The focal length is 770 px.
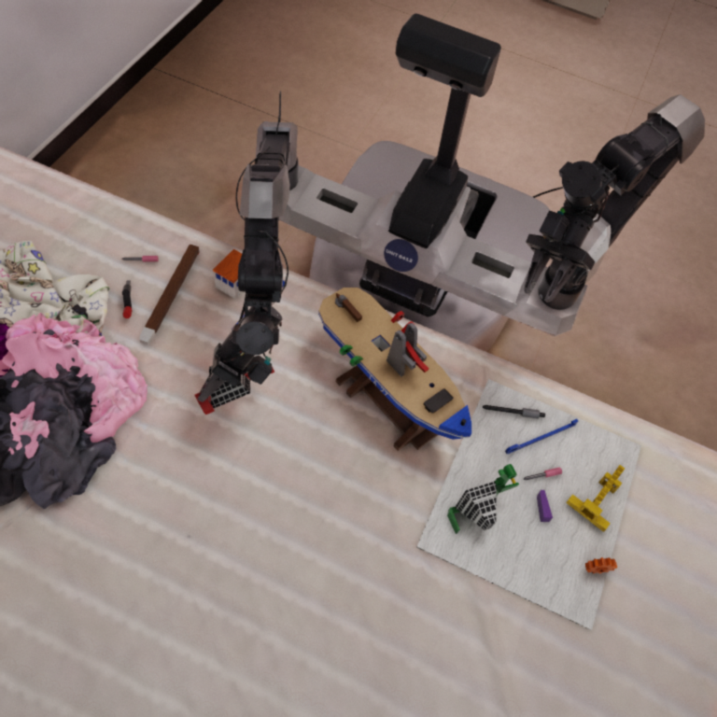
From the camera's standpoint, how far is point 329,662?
1.26m

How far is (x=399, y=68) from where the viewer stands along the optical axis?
2784mm

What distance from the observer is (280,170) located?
134.6 cm

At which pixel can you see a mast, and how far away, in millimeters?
[148,332], 1551 millimeters

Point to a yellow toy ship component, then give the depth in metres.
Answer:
(591, 512), 1.411 metres

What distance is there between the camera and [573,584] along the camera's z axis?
53.92 inches

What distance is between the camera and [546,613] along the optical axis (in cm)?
133.9

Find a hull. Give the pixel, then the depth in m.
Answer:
(392, 375), 1.417 m

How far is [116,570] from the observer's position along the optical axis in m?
1.30

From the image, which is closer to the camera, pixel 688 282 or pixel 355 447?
pixel 355 447

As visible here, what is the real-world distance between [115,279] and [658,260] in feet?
5.40

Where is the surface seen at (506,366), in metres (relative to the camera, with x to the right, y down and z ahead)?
(0.312, 0.017, 1.623)

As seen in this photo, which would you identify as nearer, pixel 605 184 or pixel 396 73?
pixel 605 184

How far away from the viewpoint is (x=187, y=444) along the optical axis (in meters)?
1.44

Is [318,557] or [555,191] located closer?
[318,557]

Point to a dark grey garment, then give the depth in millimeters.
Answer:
(65, 438), 1368 millimeters

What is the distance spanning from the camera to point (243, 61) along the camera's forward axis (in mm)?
2708

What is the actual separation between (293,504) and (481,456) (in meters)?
0.37

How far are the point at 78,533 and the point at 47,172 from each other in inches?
35.54

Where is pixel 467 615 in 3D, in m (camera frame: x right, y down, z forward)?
(0.187, 0.442, 1.322)

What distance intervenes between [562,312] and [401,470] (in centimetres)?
49.0
